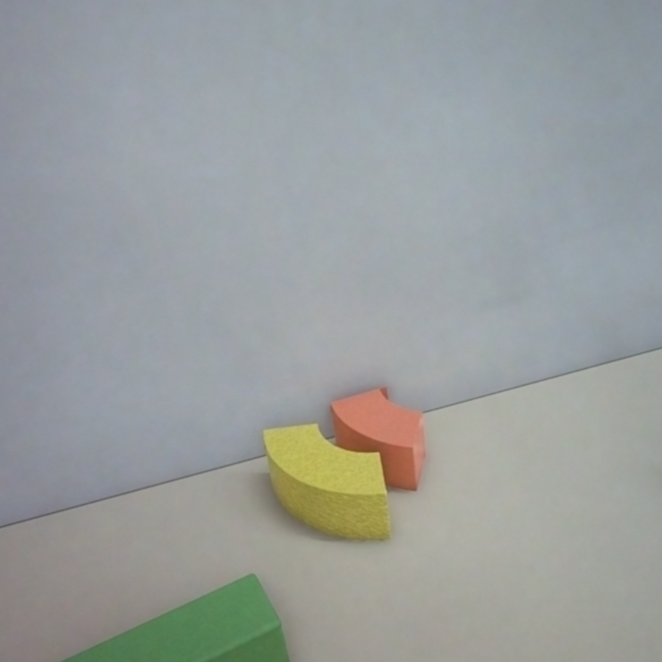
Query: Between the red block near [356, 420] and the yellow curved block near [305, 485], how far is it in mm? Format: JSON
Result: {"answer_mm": 87}
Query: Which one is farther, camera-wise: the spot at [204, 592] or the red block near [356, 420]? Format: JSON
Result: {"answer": "red block near [356, 420]"}
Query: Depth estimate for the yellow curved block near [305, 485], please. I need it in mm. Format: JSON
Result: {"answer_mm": 566}
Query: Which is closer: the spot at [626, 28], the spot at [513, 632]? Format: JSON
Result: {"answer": "spot at [513, 632]"}
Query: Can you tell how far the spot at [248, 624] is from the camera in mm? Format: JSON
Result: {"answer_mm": 455}
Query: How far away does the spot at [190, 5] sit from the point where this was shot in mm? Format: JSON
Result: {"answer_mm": 491}
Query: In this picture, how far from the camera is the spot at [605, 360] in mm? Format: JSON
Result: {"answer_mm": 750}
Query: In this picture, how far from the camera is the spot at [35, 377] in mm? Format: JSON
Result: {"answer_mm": 582}
